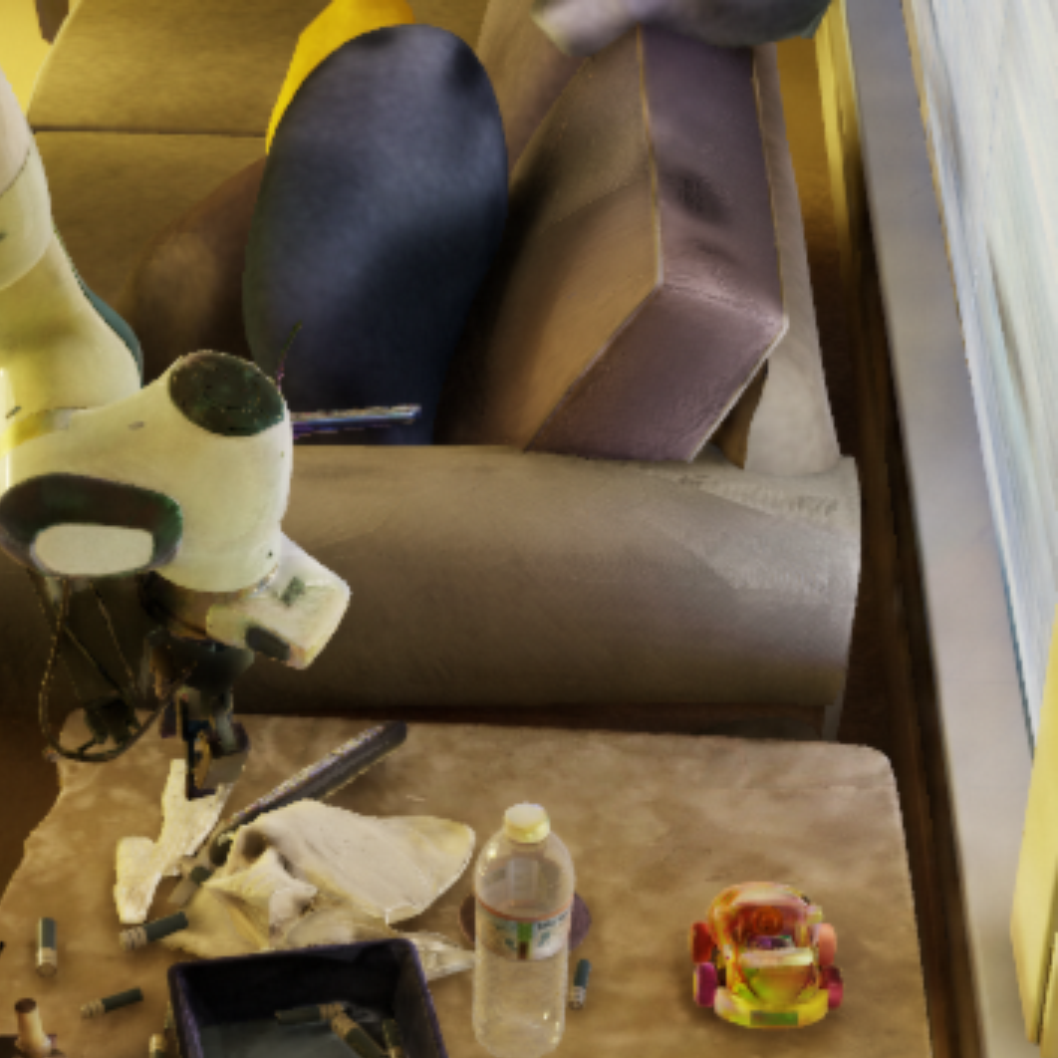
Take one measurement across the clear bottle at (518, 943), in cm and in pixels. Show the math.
Real span ≈ 6.0 cm
Endpoints: (475, 943), (567, 945)
Span in pixels = √((567 - 475)² + (945 - 943)²) = 92 px
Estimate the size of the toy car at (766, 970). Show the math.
Real span ≈ 10.1 cm
Endpoints: (766, 882), (766, 1027)
Span in pixels = 1027 - 882 = 145 px
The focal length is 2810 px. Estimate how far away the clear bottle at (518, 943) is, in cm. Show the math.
Distance = focal length × real span / span in pixels = 2810 × 6.0 / 92 = 183.3 cm
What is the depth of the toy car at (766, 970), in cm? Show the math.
Distance = focal length × real span / span in pixels = 2810 × 10.1 / 145 = 195.7 cm
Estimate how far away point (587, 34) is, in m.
2.696
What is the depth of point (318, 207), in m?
2.375
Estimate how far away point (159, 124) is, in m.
3.433
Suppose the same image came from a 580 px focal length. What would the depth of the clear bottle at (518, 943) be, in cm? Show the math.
Distance = focal length × real span / span in pixels = 580 × 6.0 / 92 = 37.8 cm
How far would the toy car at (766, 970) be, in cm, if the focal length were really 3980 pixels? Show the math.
Distance = focal length × real span / span in pixels = 3980 × 10.1 / 145 = 277.2 cm
